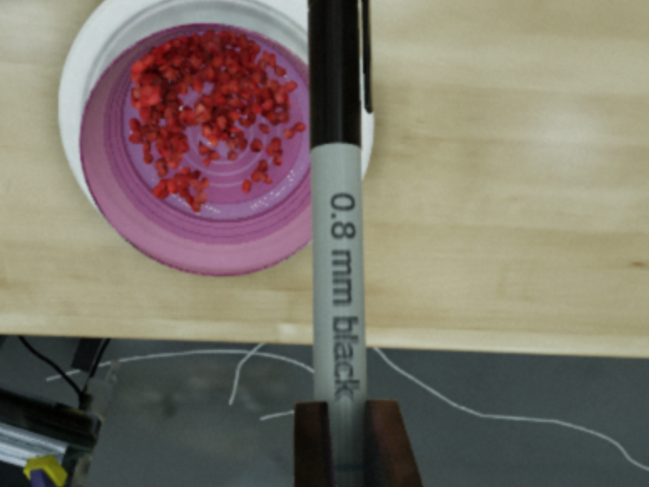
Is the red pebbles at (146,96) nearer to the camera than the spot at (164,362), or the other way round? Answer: The red pebbles at (146,96).
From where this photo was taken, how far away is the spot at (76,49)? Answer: 268 mm.
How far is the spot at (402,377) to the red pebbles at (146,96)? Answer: 1537 mm.
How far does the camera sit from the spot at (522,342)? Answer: 411 mm.
